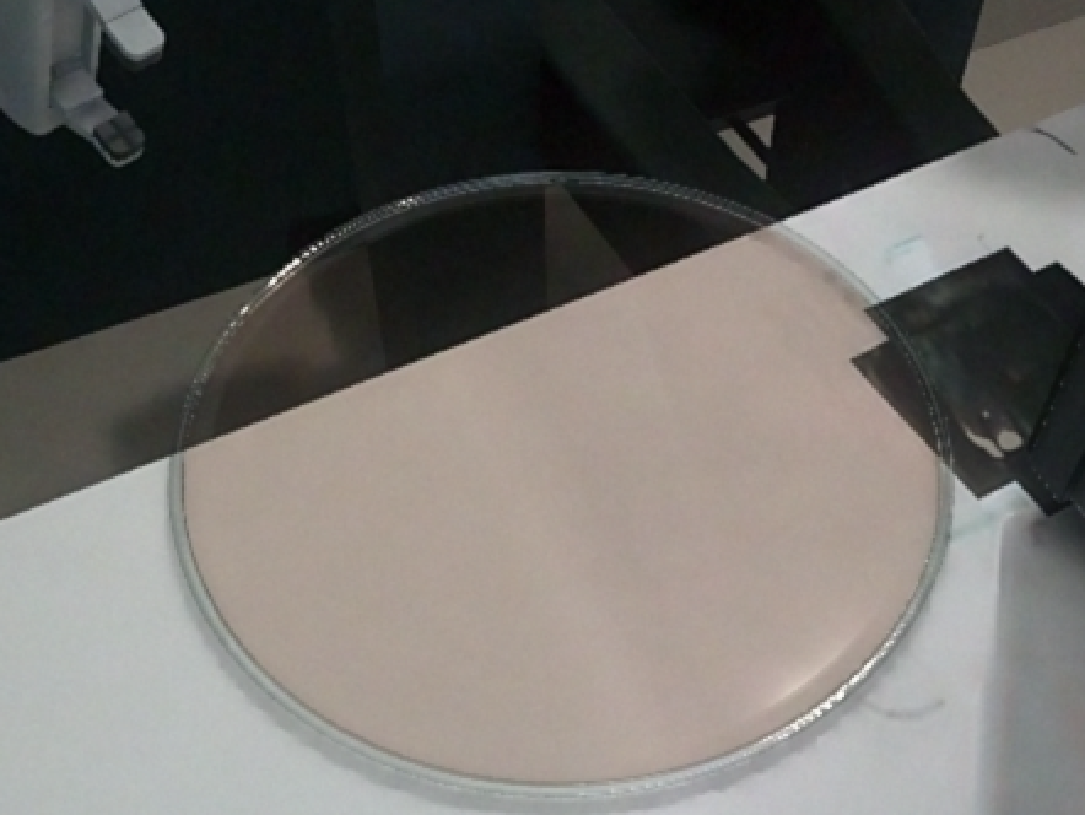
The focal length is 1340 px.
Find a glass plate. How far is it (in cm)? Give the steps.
Location: (477, 526)
Edges: (169, 484), (954, 484)
Size in the image = 954 - 169 = 785 px
Physical size: about 36.0 cm
Distance from the camera = focal length * physical size / size in the image = 1340 * 36.0 / 785 = 61.5 cm
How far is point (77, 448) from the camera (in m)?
1.560
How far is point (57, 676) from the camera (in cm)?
55.0
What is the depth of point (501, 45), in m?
1.110
